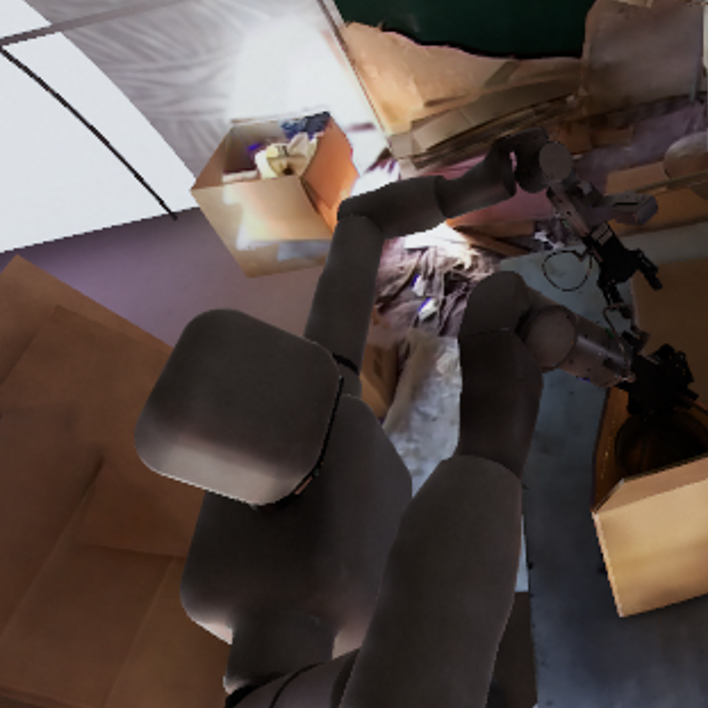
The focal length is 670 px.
1. Find the depth of the brown cardboard box at (663, 481). Measure in centimetres. Answer in JSON.
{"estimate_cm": 68}
2. depth of the point at (165, 579)
Measure in centimetres. Answer in JSON.
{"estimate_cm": 208}
3. How far away does the point at (374, 196) sit from the point where this was shot, in centimetres? Answer in JSON.
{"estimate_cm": 110}
4. Are the camera and the point at (413, 224) more than 200 cm apart? Answer in JSON.
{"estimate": false}
5. please estimate depth for the point at (83, 597)
Measure in centimetres. Answer in JSON.
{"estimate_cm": 199}
6. Tell me how far it is between the point at (465, 383) and the brown cardboard box at (663, 481). Measure in centimetres. Answer in JSON.
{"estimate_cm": 28}
7. I'd like the distance from the camera to the point at (39, 681). Measure in centimetres. Answer in JSON.
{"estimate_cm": 187}
8. Estimate the distance from the camera to the point at (160, 668). Measure in centimetres. Answer in JSON.
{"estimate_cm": 197}
